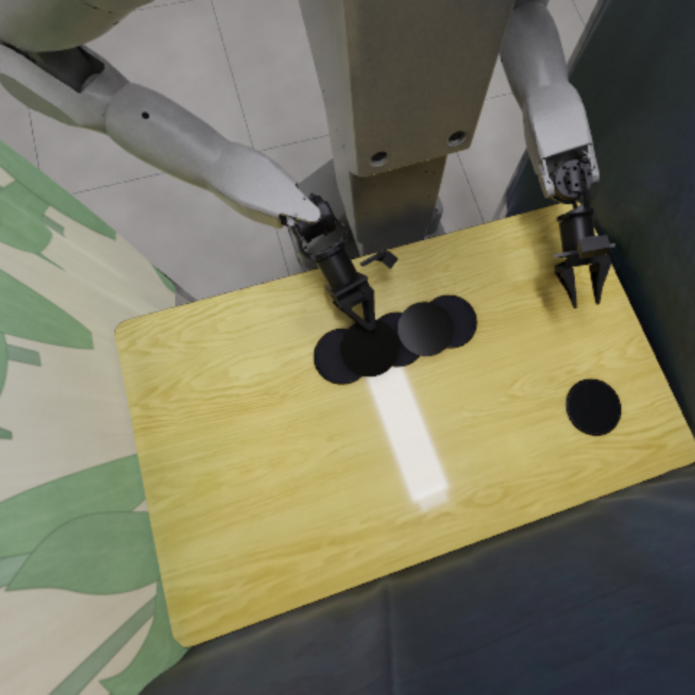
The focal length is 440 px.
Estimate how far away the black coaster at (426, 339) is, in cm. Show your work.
Real span ≈ 11.3 cm
Edge pixels: (397, 328), (452, 328)
Span in the image = 452 - 397 = 55 px
Depth = focal length · real span / span in the image = 440 · 11.3 / 55 = 90.4 cm
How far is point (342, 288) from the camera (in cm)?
75.4
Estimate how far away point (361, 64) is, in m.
0.47
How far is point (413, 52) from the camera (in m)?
0.47
